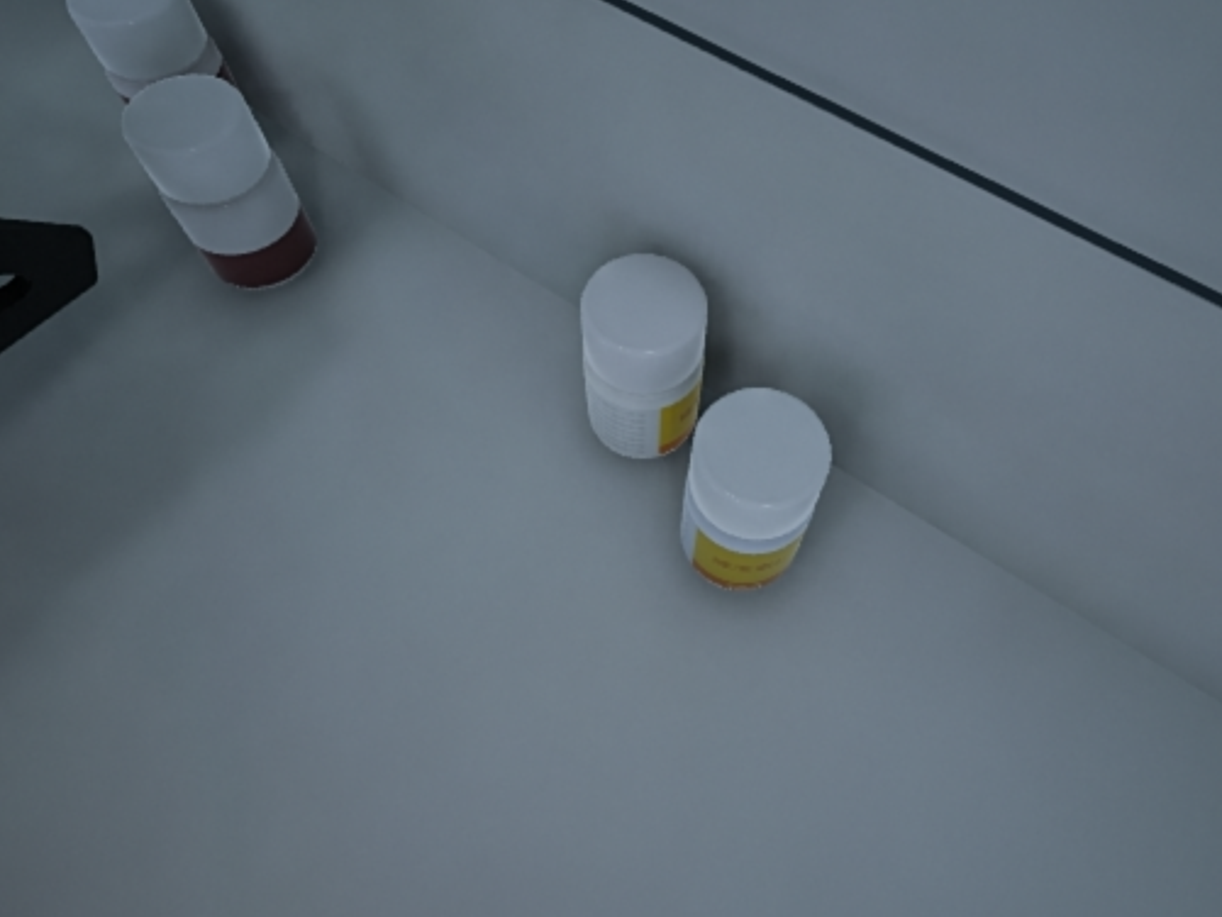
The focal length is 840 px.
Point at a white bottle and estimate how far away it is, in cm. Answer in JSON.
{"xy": [623, 430], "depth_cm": 21.5}
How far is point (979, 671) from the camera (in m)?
0.207
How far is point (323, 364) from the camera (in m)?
0.240
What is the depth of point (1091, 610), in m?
0.210
